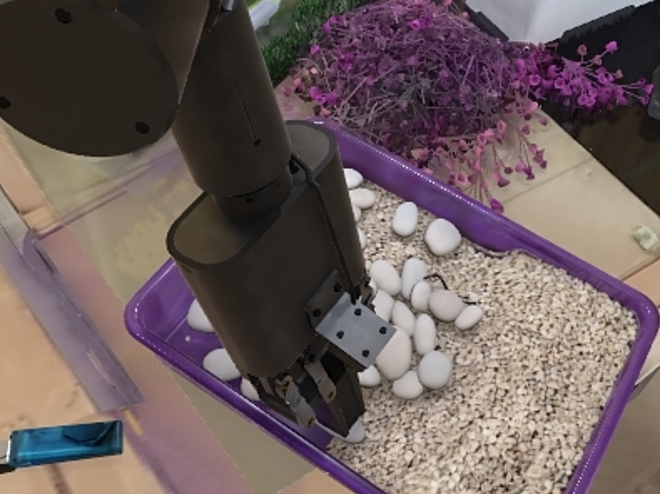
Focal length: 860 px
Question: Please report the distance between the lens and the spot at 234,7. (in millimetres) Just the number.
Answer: 314

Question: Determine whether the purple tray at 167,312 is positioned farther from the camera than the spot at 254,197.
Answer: yes

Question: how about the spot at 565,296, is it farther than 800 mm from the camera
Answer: no

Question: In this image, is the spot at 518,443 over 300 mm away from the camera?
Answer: yes

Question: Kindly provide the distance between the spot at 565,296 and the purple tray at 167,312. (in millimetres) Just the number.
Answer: 277

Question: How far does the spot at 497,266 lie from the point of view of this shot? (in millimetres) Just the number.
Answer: 633

